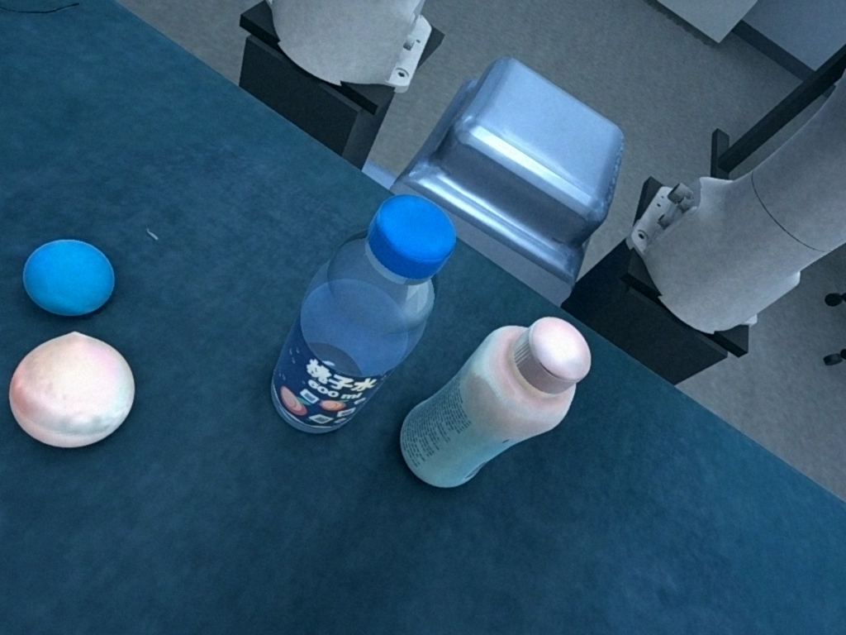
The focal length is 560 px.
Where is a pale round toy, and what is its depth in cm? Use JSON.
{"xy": [57, 391], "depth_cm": 29.9}
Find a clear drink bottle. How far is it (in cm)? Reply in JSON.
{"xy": [361, 316], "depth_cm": 27.5}
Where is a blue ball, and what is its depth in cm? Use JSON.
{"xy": [49, 271], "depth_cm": 34.5}
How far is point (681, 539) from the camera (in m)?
0.49
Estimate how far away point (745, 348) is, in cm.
64.2
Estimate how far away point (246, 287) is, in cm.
44.3
